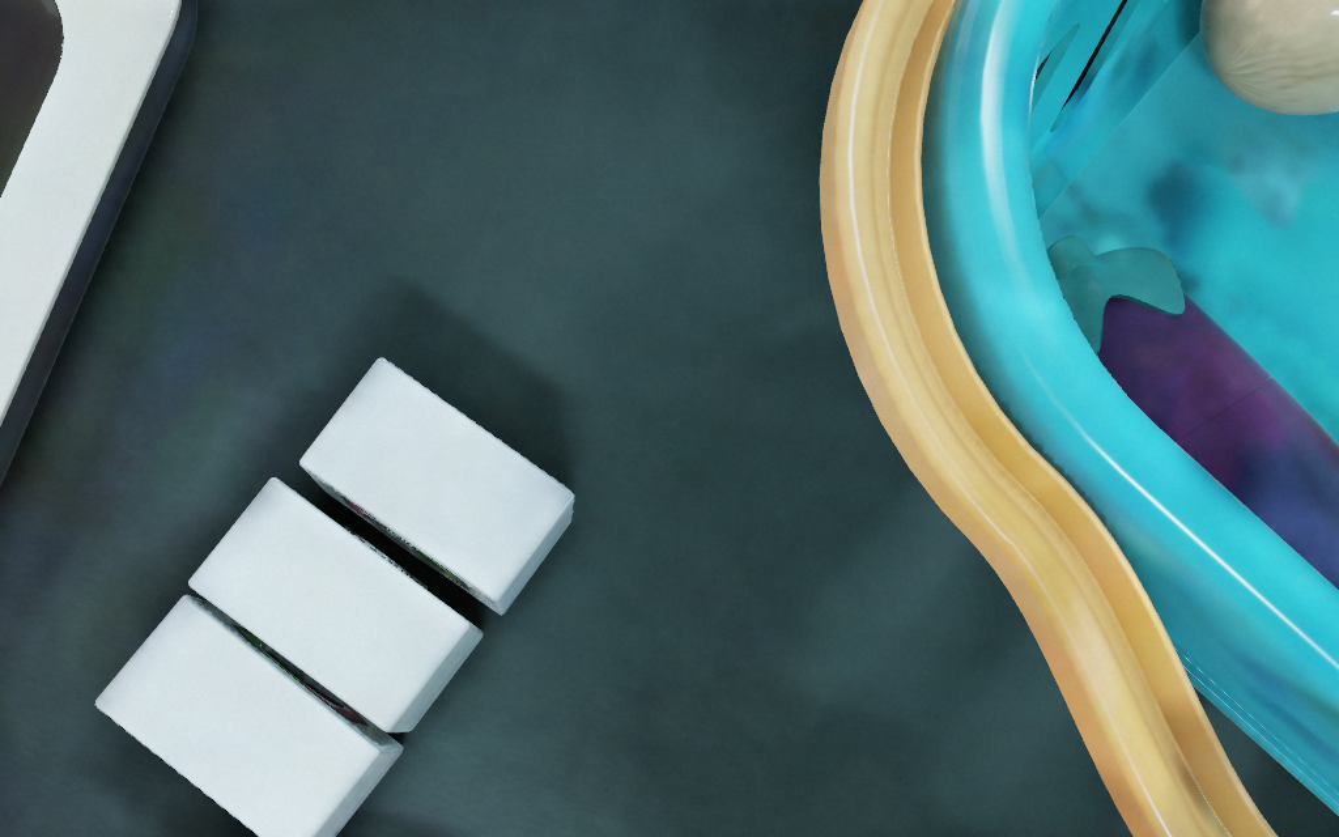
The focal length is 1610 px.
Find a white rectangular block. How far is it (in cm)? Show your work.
Location: (258, 563)
Edges: (230, 528), (444, 687)
Size in pixels = sqrt((444 - 230)^2 + (687 - 528)^2) = 267 px
Real size: about 4.2 cm
Depth = focal length * real size / size in pixels = 1610 * 4.2 / 267 = 25.3 cm
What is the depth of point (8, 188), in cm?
23.8
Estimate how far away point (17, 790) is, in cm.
25.9
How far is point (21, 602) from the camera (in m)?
0.263
